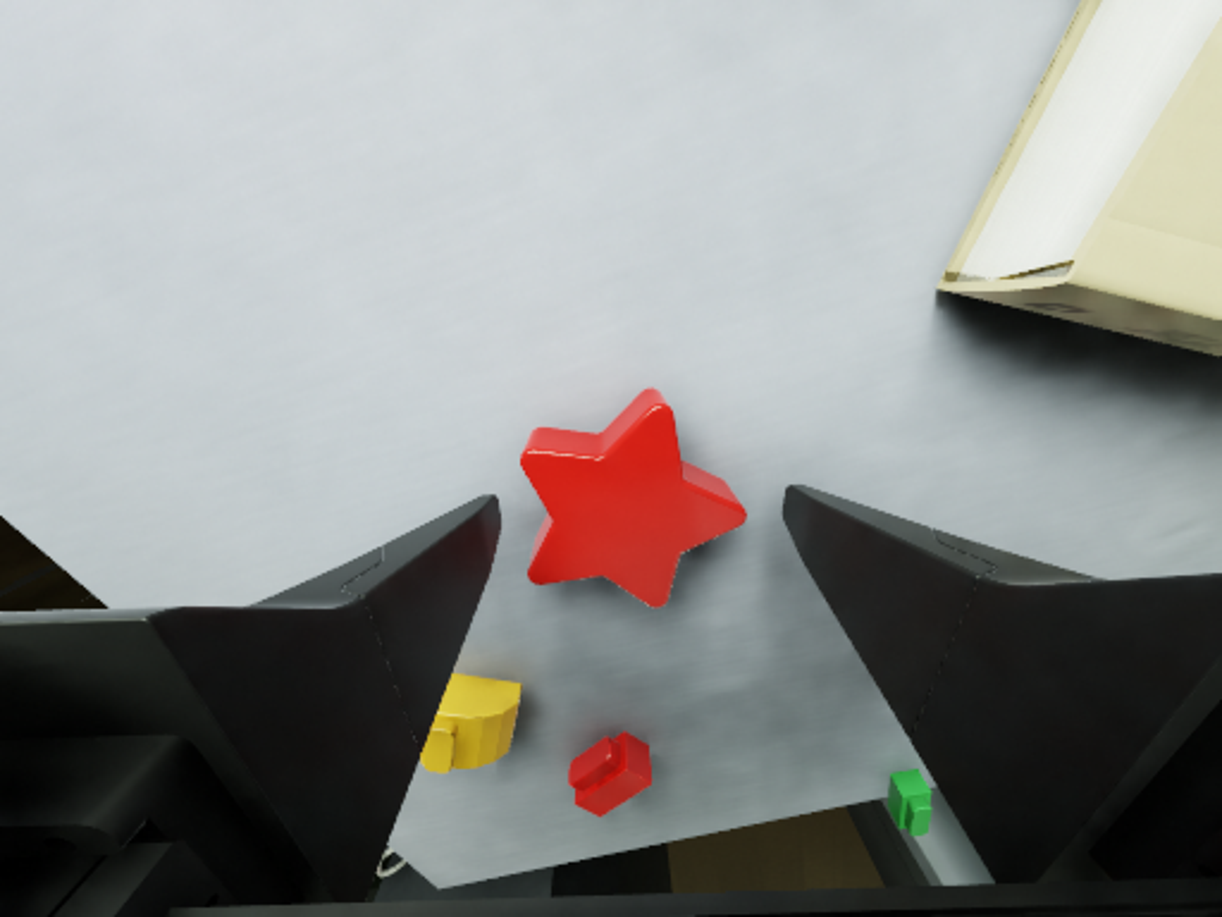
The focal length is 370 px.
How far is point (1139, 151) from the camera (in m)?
0.06
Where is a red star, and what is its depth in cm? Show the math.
Pixel: (631, 524)
Endpoints: (552, 427), (670, 589)
Apparent size = √((670 - 552)² + (589 - 427)²) = 200 px
Real size ≈ 5.8 cm
Depth = focal length · real size / apparent size = 370 · 5.8 / 200 = 10.7 cm
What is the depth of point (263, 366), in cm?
10.2
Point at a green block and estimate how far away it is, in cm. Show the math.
Pixel: (917, 820)
Endpoints: (909, 771), (909, 830)
Apparent size = 830 - 771 = 59 px
Real size ≈ 2.7 cm
Depth = focal length · real size / apparent size = 370 · 2.7 / 59 = 16.9 cm
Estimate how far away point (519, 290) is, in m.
0.10
